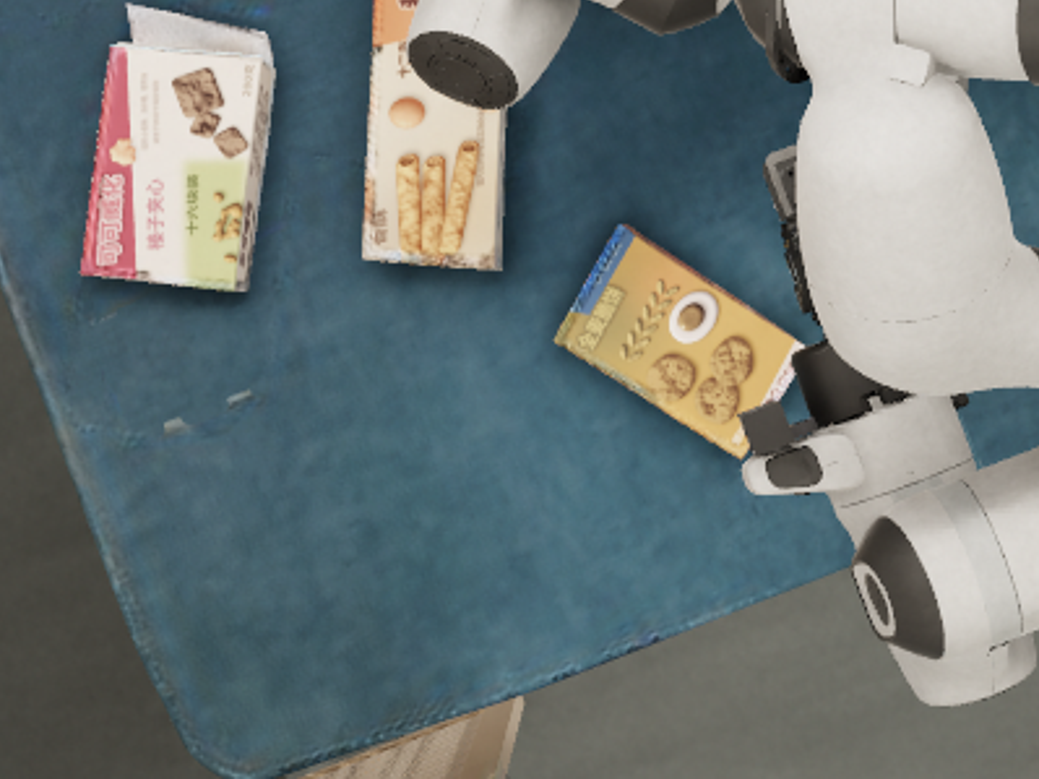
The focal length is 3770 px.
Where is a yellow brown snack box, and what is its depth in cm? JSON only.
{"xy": [683, 373], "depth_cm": 246.8}
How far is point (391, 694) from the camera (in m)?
2.482
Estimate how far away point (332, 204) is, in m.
2.500
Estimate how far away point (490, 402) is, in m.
2.490
